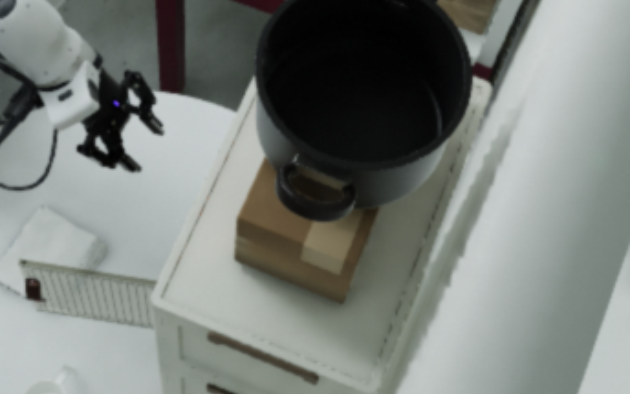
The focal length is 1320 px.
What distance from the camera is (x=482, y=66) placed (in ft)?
9.076

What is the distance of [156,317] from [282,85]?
13.53 inches

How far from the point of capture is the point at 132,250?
8.257 feet

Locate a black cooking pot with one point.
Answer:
(374,118)

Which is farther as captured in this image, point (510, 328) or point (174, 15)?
point (174, 15)

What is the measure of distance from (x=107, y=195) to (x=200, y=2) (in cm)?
115.4

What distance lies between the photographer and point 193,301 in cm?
163.9

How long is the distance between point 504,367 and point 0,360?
191.9 cm

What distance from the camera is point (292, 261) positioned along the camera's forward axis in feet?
5.184

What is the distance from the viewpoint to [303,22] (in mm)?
1540

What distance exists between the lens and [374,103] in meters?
1.586

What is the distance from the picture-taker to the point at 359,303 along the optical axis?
1.657m

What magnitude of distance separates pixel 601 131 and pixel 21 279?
1953 millimetres

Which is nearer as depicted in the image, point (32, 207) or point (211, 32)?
point (32, 207)

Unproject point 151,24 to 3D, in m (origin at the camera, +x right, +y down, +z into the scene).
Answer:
(-0.443, -0.466, 3.538)

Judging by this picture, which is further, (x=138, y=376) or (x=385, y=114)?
(x=138, y=376)

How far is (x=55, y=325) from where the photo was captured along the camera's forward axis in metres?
2.450

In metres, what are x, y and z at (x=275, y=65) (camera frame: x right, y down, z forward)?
(-0.047, -0.158, 1.576)
